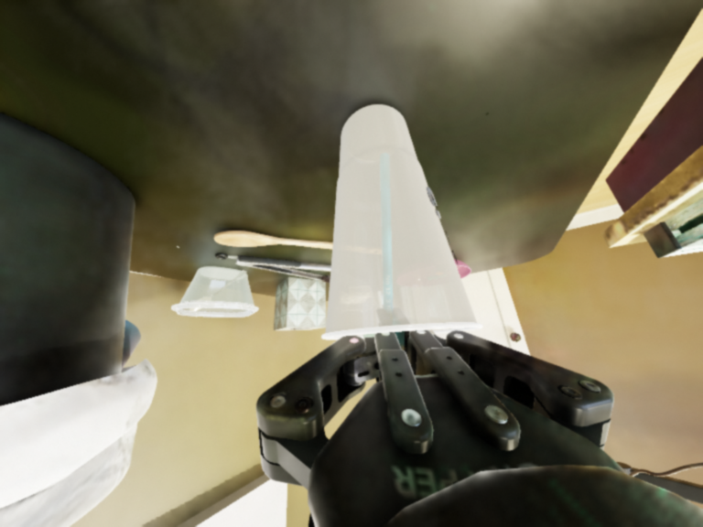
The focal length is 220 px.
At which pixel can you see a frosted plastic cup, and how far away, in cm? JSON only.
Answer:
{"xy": [398, 219], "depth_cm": 12.4}

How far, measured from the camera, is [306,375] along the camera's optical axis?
3.52 inches

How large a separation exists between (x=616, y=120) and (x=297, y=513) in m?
1.128

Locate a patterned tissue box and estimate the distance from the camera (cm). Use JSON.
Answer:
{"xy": [299, 314], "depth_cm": 56.6}

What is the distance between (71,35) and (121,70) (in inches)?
0.84

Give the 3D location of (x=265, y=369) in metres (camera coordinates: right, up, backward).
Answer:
(-0.281, -0.348, -0.720)

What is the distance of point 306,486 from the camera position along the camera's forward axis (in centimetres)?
6.6

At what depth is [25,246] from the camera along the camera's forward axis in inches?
6.02

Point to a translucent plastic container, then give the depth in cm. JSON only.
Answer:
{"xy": [216, 283], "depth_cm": 46.0}

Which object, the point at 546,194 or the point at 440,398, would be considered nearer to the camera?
the point at 440,398

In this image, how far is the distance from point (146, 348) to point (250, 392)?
304 millimetres

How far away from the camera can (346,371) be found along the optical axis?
0.372 feet

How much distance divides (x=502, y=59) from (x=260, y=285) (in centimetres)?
65.8

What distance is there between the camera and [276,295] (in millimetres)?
643

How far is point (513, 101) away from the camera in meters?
0.180

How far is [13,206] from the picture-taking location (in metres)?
0.154

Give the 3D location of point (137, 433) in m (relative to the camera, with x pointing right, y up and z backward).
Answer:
(-0.439, -0.349, -0.450)

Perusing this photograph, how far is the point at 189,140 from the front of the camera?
196mm

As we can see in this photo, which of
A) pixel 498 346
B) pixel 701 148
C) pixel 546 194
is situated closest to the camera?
pixel 498 346

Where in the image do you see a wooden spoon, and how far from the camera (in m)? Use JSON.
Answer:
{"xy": [224, 238], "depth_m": 0.347}

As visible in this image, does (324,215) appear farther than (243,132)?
Yes
